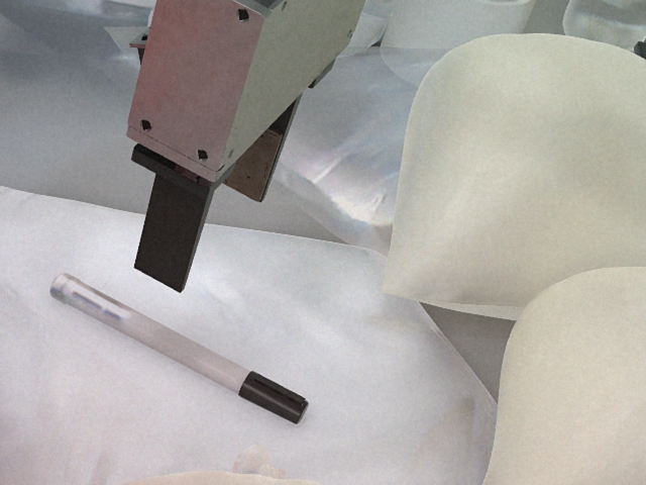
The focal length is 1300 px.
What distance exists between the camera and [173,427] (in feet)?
2.151

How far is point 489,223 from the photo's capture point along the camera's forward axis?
75.1 cm

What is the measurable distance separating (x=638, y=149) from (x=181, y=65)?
36.4 centimetres

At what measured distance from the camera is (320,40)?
1.925 feet

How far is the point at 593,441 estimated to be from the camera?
2.050 ft

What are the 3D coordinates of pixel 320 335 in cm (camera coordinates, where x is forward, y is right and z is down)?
(73.7, -0.1, 5.3)

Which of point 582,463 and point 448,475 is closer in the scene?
point 582,463

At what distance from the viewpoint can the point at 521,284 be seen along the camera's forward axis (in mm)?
754

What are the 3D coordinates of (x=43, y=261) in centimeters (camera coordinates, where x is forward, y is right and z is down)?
(72.2, -15.4, 1.0)

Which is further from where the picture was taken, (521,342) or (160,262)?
(521,342)

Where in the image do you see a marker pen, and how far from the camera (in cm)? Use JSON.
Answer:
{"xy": [97, 309], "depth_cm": 69.0}

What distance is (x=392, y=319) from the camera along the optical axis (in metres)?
0.764

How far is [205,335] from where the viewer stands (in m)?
0.712

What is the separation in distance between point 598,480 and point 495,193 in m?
0.203

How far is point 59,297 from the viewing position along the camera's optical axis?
694mm

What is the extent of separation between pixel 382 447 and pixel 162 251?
6.61 inches

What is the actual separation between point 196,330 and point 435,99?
0.739 ft

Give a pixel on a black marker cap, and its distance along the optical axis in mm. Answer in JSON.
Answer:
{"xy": [277, 401], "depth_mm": 673}

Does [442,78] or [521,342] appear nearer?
[521,342]
